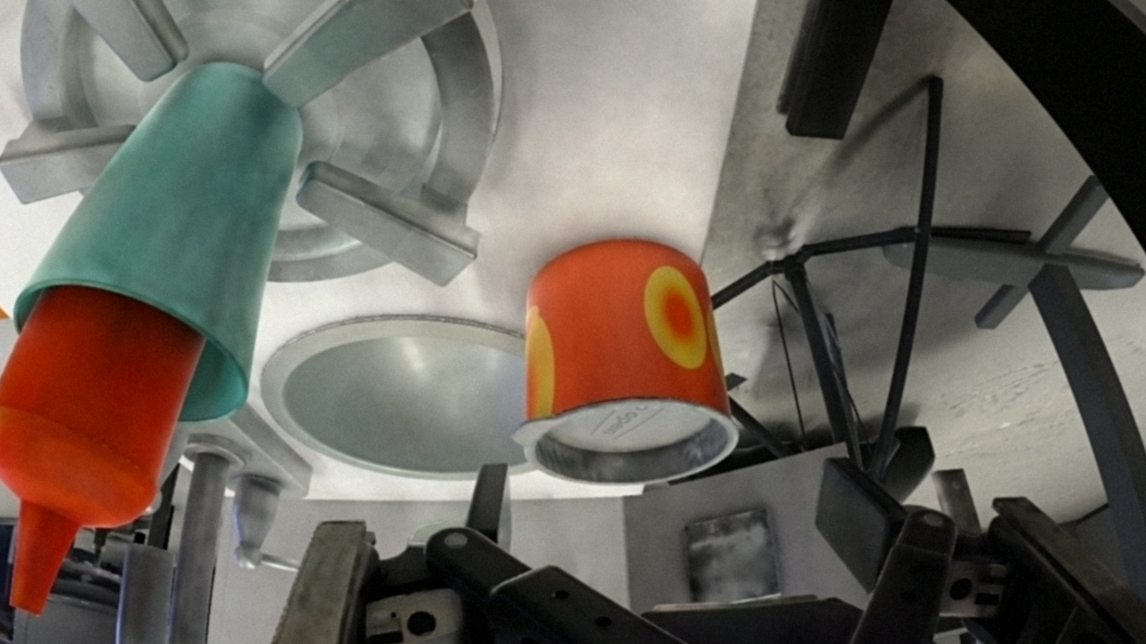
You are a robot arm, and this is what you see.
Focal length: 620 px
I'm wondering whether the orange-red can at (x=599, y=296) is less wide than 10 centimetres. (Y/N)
Y
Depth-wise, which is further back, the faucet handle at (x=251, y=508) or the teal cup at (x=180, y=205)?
It would be the faucet handle.
